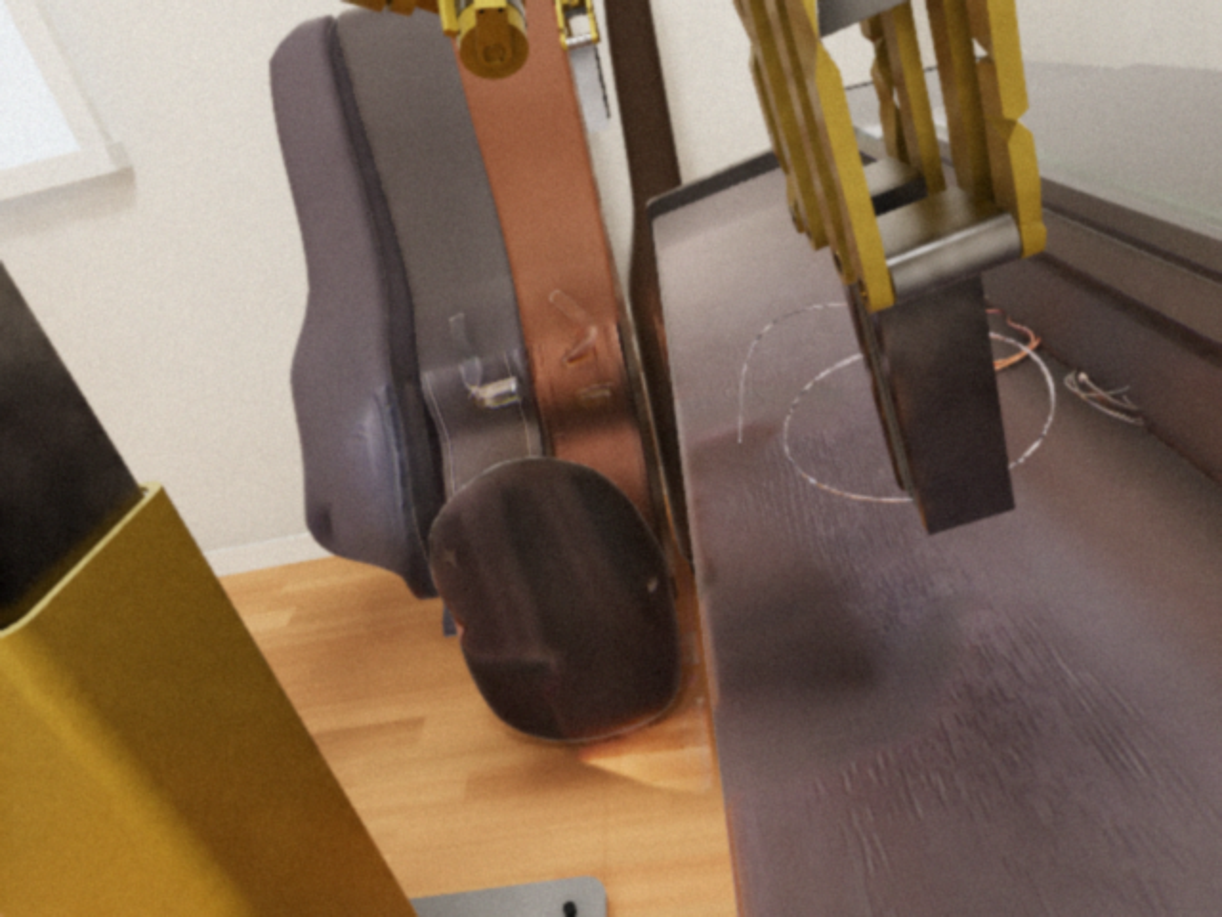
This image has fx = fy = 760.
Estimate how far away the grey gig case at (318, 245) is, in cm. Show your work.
Actual size ≈ 86.3 cm
Edge pixels: (284, 38), (372, 565)
Apparent size = √((372 − 284)² + (565 − 38)²) = 534 px
Distance from the camera = focal length × actual size / apparent size = 760 × 86.3 / 534 = 122.8 cm
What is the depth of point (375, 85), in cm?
122.5
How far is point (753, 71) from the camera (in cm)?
18.3
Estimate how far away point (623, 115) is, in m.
1.230
